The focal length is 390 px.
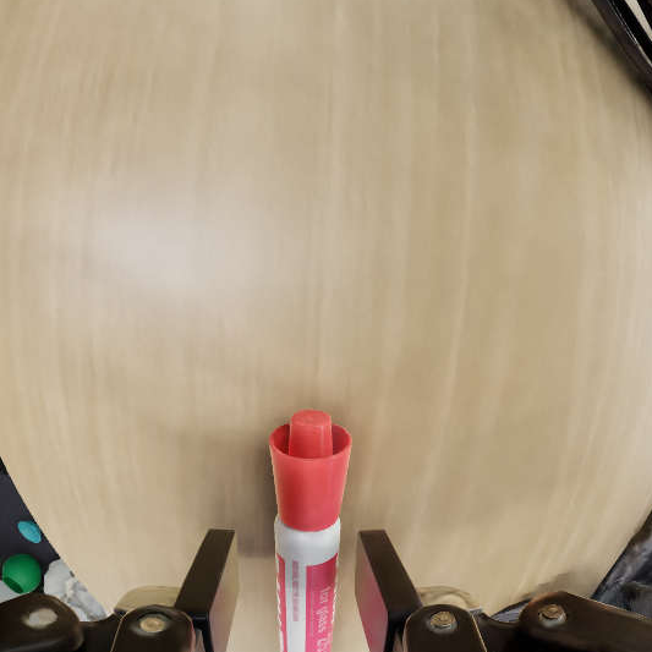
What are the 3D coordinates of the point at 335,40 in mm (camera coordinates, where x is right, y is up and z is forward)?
(4, 68, 75)

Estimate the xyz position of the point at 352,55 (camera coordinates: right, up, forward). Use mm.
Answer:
(8, 64, 76)

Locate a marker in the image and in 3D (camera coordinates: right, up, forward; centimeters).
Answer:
[296,597], at (-0.6, -7.4, 8.7)

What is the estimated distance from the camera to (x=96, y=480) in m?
0.094

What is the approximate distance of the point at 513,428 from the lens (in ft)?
0.328

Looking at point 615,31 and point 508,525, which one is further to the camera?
point 508,525

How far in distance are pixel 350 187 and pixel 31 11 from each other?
114 mm

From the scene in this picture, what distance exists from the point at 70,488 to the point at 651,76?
22.3 cm

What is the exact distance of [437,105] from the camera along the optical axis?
80 mm

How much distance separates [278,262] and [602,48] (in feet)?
0.409

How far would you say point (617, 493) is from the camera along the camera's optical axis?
11.3 cm

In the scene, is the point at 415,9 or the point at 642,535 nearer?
the point at 415,9

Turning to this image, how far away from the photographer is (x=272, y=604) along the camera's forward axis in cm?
10.9

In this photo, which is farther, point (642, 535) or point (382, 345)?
point (642, 535)

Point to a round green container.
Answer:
(14, 574)

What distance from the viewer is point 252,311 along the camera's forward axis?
0.087 meters

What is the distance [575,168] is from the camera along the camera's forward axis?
86 millimetres

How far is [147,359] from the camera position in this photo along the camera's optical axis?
0.088 m

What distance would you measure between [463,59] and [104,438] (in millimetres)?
139
